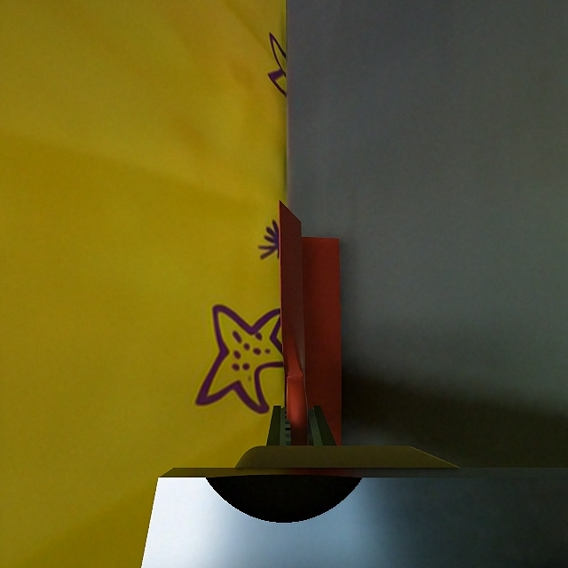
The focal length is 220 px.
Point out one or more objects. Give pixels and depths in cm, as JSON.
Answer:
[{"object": "red envelope", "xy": [319, 371], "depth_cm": 17.6}]

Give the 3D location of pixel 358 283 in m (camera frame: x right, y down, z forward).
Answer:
(0.057, 0.000, 0.173)

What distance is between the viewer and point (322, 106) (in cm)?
19.9

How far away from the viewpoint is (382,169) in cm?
16.3

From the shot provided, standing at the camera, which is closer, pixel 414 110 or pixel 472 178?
pixel 472 178

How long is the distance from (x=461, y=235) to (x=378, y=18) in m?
0.177

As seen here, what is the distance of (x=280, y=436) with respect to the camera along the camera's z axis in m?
0.083

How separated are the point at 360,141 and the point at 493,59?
77mm

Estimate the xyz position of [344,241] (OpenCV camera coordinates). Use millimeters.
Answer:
(49, -34, 182)

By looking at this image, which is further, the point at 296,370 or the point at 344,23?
the point at 344,23

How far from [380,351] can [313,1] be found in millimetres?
319

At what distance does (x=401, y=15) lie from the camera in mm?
156

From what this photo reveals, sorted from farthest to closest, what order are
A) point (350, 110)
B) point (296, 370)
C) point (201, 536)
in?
1. point (350, 110)
2. point (296, 370)
3. point (201, 536)

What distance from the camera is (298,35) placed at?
22.1cm

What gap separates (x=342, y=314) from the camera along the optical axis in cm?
18.2

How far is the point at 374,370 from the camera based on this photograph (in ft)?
0.534

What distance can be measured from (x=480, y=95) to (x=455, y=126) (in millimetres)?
17

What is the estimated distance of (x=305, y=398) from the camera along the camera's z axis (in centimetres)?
9.6
